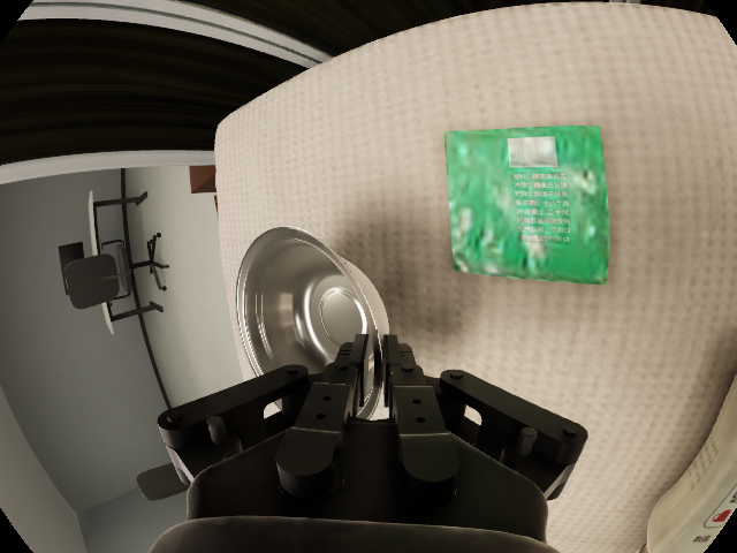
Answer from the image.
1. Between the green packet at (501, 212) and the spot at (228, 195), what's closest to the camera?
Comparing the green packet at (501, 212) with the spot at (228, 195), the nearer to the camera is the green packet at (501, 212).
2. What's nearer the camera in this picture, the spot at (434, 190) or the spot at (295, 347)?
Of the spot at (434, 190) and the spot at (295, 347), the lower depth value goes to the spot at (434, 190).
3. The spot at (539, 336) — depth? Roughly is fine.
The camera is separated from the spot at (539, 336) by 16 centimetres.
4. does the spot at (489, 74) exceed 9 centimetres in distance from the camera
yes
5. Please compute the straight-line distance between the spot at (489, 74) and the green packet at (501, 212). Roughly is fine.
The spot at (489, 74) and the green packet at (501, 212) are 9 centimetres apart.
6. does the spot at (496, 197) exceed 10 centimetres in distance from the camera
yes
